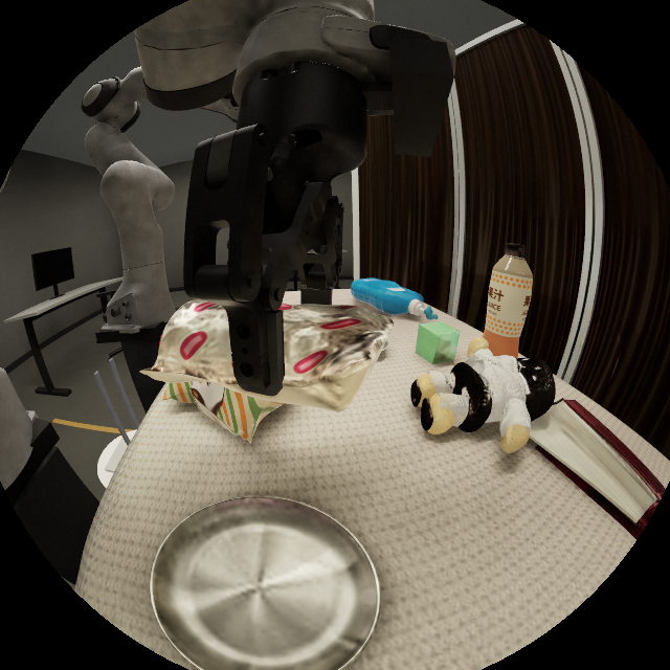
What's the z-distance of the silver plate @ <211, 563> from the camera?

about 10.1 centimeters

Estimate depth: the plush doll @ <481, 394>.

about 21.0 centimeters

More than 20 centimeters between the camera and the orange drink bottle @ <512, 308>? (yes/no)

yes

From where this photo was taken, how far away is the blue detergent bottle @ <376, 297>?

about 61.5 centimeters

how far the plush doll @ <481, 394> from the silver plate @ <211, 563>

about 26.2 centimeters

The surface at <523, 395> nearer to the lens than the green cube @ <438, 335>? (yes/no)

yes

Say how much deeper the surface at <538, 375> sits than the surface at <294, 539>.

about 7.7 centimeters

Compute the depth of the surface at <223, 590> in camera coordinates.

about 8.4 centimeters

